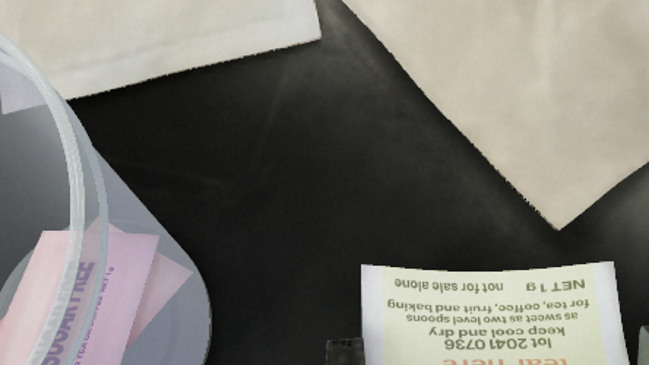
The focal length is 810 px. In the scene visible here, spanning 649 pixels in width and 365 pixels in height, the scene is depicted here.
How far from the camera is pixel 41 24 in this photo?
0.28 m

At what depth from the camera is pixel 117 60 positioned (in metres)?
0.27

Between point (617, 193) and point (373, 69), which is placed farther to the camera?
point (373, 69)

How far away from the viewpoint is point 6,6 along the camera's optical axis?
280 millimetres

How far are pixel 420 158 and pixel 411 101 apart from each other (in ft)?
0.06

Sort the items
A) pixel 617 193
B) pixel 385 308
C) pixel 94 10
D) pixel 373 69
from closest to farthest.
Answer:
1. pixel 385 308
2. pixel 617 193
3. pixel 373 69
4. pixel 94 10

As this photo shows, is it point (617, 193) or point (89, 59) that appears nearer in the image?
point (617, 193)

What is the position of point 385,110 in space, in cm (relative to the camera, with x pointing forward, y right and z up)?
(25.1, 1.9, 2.2)

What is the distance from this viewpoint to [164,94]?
26.5cm

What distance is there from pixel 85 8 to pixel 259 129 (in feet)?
0.25

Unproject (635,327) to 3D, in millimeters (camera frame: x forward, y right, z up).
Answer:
(219, 85, -40)

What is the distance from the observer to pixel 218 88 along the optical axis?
262 mm

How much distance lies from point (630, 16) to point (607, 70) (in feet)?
0.06

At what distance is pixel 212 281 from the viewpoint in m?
0.24

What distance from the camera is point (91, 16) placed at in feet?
0.91

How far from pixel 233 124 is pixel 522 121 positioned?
0.293 ft

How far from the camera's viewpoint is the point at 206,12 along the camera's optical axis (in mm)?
269

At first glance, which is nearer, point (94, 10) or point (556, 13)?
point (556, 13)

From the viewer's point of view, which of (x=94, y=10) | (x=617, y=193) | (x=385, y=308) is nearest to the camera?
(x=385, y=308)

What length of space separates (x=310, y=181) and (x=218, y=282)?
0.133 ft

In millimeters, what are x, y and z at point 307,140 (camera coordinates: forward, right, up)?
(252, -5, 13)

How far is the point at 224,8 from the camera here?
0.27m

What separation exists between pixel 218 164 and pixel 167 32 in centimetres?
4.9
